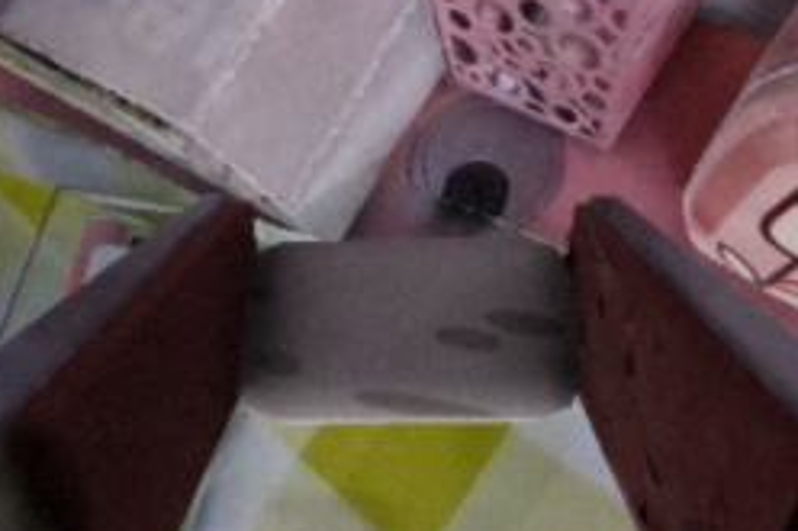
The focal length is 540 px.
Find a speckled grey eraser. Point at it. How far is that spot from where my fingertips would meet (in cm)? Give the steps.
Where the fingertips would meet: at (407, 273), depth ≈ 7.5 cm
Speckled grey eraser: at (481, 297), depth ≈ 6.7 cm
Ahead = object depth - fingertip depth = 6.7 - 7.5 = -0.8 cm
Right of the fingertips ≈ 0.9 cm
Down from the fingertips ≈ 0.3 cm
Straight-line distance = √(ahead² + right² + down²) = √((-0.8)² + 0.9² + 0.3²) = 1.2 cm
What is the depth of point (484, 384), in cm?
6.3
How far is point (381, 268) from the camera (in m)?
0.07
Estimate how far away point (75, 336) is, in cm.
4.0
